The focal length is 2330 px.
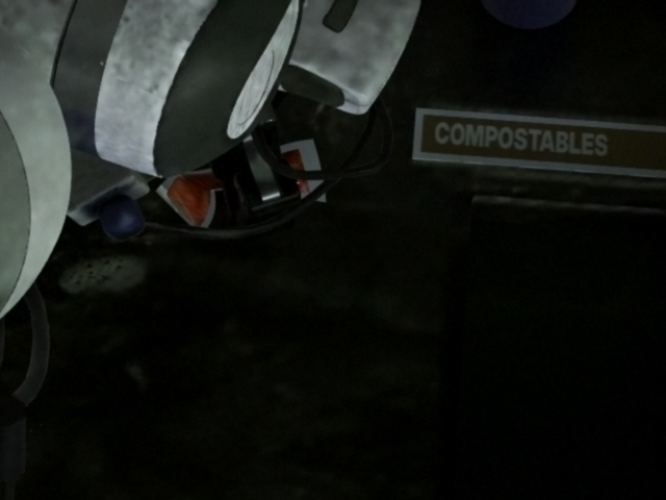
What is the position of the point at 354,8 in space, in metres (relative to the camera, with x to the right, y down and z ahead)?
(0.009, -0.107, 1.037)

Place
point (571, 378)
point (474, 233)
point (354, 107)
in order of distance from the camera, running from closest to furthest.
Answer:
point (354, 107) → point (474, 233) → point (571, 378)

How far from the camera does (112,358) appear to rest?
3.938 ft

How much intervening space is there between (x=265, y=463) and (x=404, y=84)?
0.232 m

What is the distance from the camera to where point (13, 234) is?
2.228 feet

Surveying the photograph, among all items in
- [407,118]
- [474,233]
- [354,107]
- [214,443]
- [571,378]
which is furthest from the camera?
[571,378]

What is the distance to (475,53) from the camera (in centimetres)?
128.2

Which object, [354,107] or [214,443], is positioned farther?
[214,443]

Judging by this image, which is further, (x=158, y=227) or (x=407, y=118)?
(x=407, y=118)

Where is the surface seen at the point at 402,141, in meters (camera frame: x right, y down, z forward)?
(0.037, -0.059, 1.257)

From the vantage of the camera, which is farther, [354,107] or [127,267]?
[127,267]

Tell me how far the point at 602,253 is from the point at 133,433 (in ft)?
1.176

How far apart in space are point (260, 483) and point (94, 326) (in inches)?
4.84

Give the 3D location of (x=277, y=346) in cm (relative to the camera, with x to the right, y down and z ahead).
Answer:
(-2.9, 5.0, 120.4)

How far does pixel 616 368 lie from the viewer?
1.547 metres

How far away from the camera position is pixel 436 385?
1195mm

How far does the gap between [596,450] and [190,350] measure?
0.545 metres

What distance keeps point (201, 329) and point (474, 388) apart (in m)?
0.423

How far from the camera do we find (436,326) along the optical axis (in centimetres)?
120.9

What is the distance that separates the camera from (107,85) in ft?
2.958

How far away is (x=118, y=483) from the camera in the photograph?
1.170 meters

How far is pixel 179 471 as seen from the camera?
117.3 centimetres

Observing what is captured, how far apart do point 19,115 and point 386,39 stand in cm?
36.4
